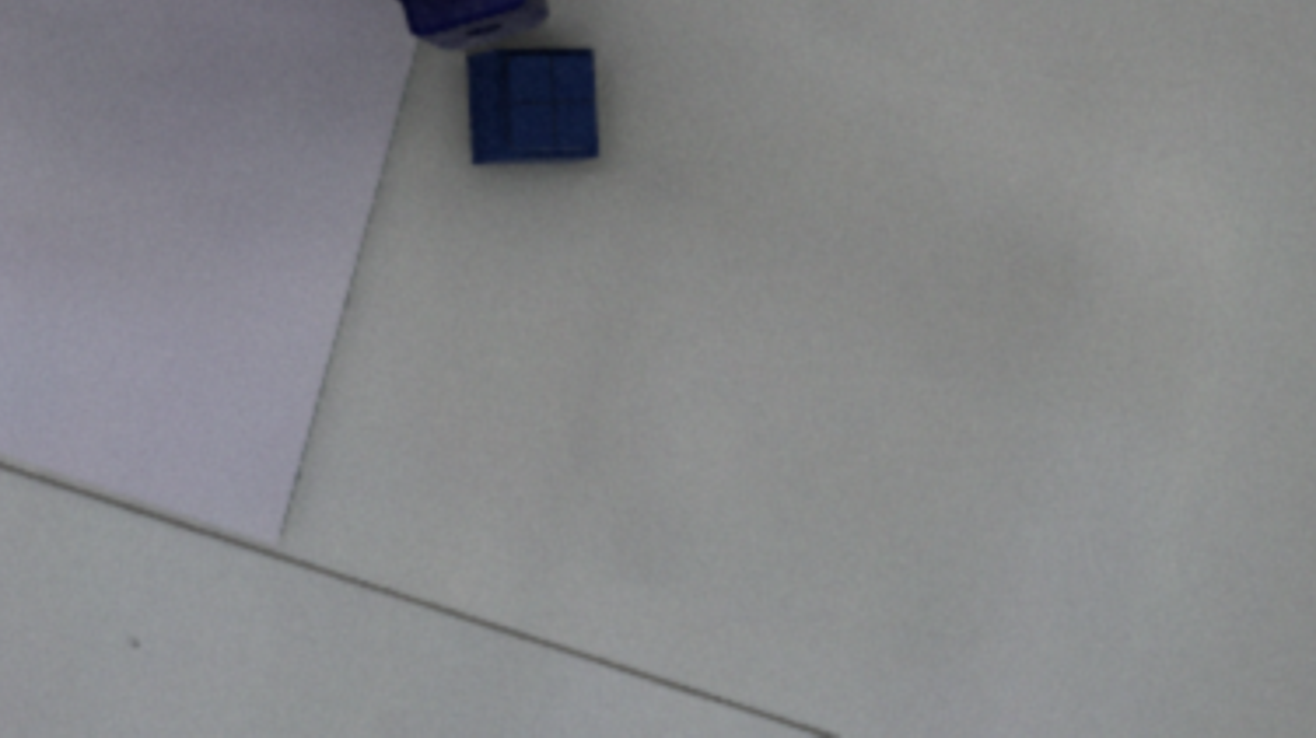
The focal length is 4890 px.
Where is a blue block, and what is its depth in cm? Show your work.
Pixel: (526, 127)
Edge pixels: (469, 106), (594, 106)
Apparent span = 594 - 469 = 125 px
Actual span ≈ 3.6 cm
Depth = focal length · actual span / apparent span = 4890 · 3.6 / 125 = 140.8 cm
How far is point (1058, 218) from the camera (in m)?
1.452
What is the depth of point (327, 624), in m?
1.359
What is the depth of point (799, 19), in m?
1.428
